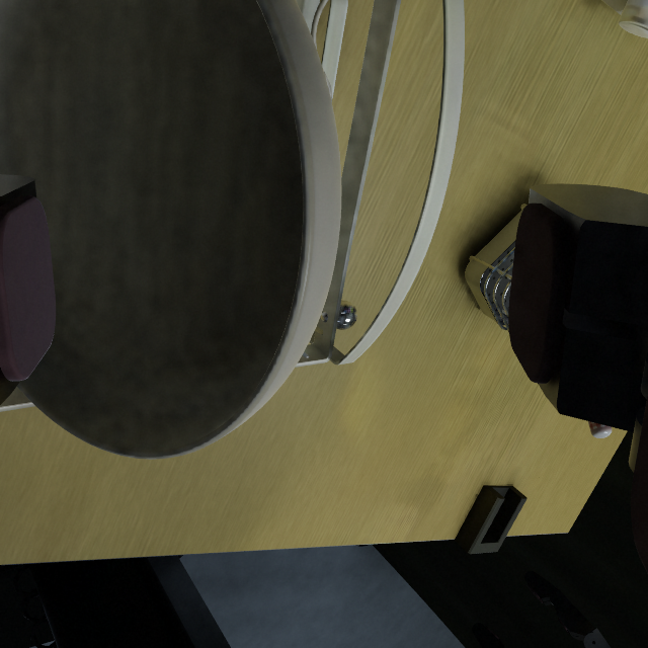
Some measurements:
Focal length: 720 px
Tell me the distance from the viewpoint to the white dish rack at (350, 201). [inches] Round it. Depth: 16 inches.
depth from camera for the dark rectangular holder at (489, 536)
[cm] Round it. I'd say 81 centimetres.
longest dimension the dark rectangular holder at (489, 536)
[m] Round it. Looks like 0.09 metres.
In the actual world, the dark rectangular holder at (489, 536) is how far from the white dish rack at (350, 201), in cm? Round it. Estimated: 54 centimetres.
